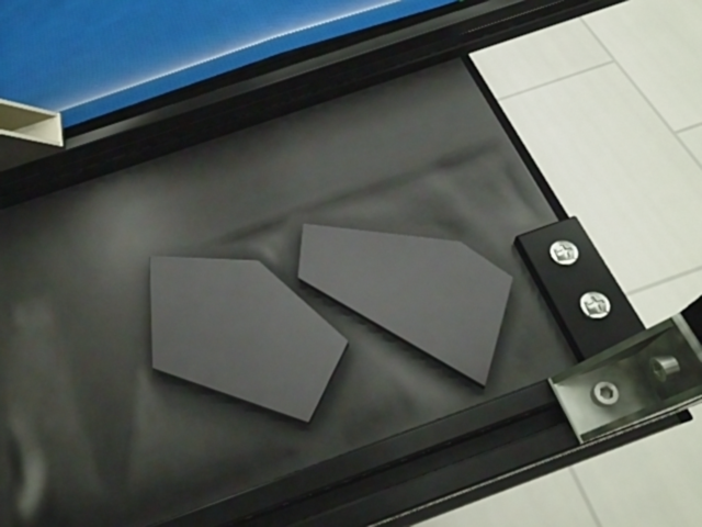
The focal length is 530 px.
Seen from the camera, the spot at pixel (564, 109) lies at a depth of 1.13 m.
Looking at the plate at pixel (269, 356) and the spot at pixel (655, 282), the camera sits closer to the plate at pixel (269, 356).
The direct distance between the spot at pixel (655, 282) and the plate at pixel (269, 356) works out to 0.95 m.
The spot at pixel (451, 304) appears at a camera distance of 0.18 m.
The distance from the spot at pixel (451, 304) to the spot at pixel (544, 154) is 1.00 m.
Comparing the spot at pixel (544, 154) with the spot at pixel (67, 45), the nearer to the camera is the spot at pixel (67, 45).
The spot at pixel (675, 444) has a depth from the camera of 0.82 m.
